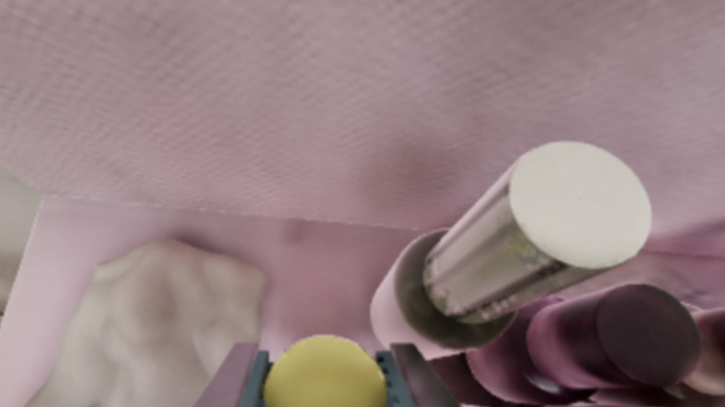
Query: camera to the spot at [523, 396] distance pls
Result: 9.5 cm
Query: what is distance of the spot at [168, 166] to the camera
Result: 10.2 cm
Query: How far are the spot at [371, 187] and the spot at [523, 396] from each other?
Result: 6.5 cm
Query: I'd like the distance from the camera to the spot at [75, 110].
Result: 8.2 cm
Query: Can you tell me which is farther away, the spot at [135, 176] or the spot at [215, 121]?
Result: The spot at [135, 176]
Query: how far the spot at [716, 322] from the spot at [75, 110]
Result: 14.0 cm
Query: How far is the spot at [371, 187] from me, looking through this camera?
Result: 10.8 cm
